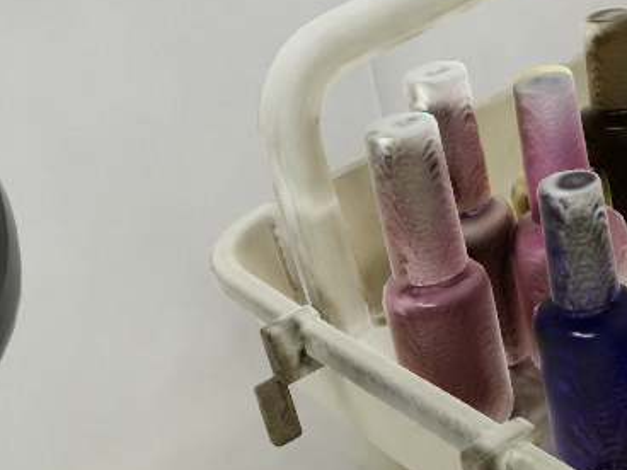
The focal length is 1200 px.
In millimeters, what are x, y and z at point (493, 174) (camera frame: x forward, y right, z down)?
(388, 58, -20)

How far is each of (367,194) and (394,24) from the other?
54mm

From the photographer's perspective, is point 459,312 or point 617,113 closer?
point 459,312

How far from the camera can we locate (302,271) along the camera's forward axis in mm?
358

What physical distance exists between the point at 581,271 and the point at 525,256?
4.7 cm

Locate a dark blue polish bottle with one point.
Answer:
[598,429]

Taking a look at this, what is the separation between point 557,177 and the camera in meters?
0.259

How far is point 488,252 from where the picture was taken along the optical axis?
0.311 m

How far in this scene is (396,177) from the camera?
27.5cm

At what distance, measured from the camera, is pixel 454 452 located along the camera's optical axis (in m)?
0.262

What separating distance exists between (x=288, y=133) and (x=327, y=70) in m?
0.021

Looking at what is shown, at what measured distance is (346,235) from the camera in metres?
0.355

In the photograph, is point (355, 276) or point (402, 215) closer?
point (402, 215)

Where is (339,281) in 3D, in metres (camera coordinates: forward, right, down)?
(0.355, 0.008, 0.014)

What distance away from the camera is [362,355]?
0.272 m

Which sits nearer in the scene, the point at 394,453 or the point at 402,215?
the point at 402,215

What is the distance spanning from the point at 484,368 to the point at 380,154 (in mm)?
61

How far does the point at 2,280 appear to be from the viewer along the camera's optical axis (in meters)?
0.439
